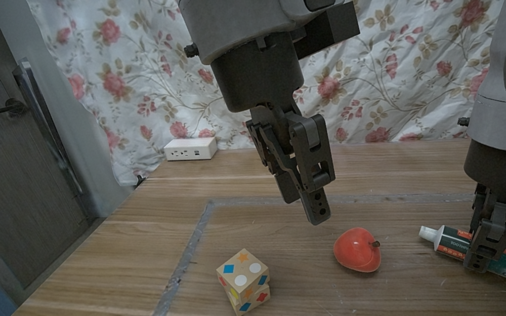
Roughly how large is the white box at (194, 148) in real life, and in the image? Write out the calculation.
Real size ≈ 15.5 cm
Edges: (164, 150), (216, 148)
Size in pixels = √((216 - 164)² + (150 - 148)²) = 52 px
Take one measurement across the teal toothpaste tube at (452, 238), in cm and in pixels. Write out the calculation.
Real size ≈ 3.8 cm
Edges: (447, 255), (456, 228)
Size in pixels = √((456 - 447)² + (255 - 228)²) = 28 px
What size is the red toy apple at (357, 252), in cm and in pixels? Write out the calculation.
Real size ≈ 5.5 cm
Edges: (357, 227), (357, 270)
Size in pixels = 270 - 227 = 43 px
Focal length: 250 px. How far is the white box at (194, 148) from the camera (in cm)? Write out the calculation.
Distance from the camera = focal length × real size / size in pixels = 250 × 15.5 / 52 = 74.5 cm
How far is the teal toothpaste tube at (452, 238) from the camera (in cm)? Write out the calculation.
Distance from the camera = focal length × real size / size in pixels = 250 × 3.8 / 28 = 33.9 cm
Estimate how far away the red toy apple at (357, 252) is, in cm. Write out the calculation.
Distance from the camera = focal length × real size / size in pixels = 250 × 5.5 / 43 = 32.0 cm
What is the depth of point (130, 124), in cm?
72.2
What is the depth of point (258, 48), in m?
0.189
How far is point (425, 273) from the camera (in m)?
0.336
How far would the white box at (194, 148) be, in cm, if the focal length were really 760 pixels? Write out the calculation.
Distance from the camera = focal length × real size / size in pixels = 760 × 15.5 / 52 = 226.5 cm
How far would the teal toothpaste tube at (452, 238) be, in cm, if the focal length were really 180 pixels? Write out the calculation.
Distance from the camera = focal length × real size / size in pixels = 180 × 3.8 / 28 = 24.4 cm
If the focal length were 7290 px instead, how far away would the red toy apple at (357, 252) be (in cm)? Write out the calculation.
Distance from the camera = focal length × real size / size in pixels = 7290 × 5.5 / 43 = 932.4 cm
